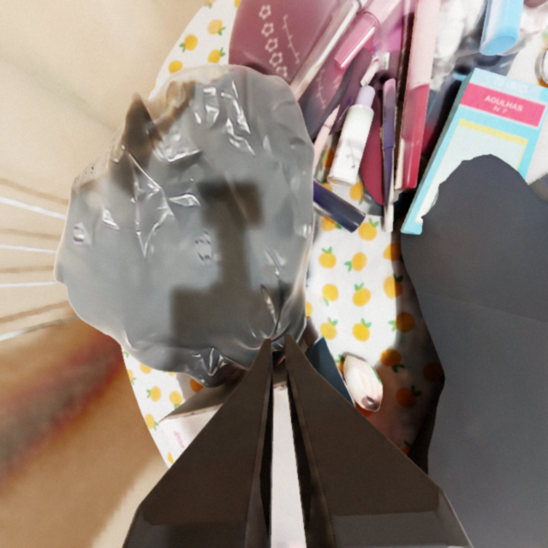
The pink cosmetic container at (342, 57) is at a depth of 7.5 inches.
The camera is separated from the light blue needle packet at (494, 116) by 6.9 inches.
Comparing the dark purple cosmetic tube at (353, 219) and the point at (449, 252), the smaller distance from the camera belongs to the point at (449, 252).
